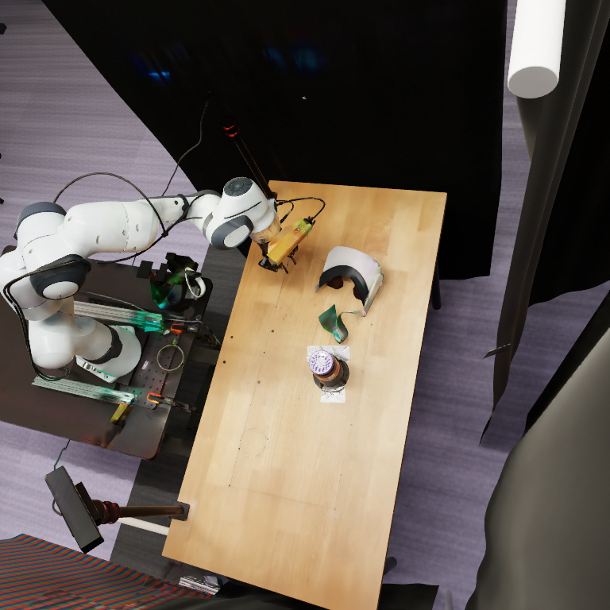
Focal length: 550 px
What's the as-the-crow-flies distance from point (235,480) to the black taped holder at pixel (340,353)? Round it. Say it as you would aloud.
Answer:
forty-six centimetres
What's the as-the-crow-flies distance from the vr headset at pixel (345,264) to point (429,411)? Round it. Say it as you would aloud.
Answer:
ninety-nine centimetres
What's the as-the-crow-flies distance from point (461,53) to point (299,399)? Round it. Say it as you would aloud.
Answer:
ninety-eight centimetres
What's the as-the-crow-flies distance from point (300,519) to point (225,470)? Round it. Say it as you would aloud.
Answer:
twenty-five centimetres
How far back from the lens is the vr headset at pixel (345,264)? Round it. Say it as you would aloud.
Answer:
one hundred sixty centimetres
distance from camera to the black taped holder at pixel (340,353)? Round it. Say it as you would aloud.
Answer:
one hundred fifty-eight centimetres
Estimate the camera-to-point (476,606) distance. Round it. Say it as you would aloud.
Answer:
one hundred sixty-six centimetres
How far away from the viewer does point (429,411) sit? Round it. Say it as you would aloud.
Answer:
two hundred thirty centimetres
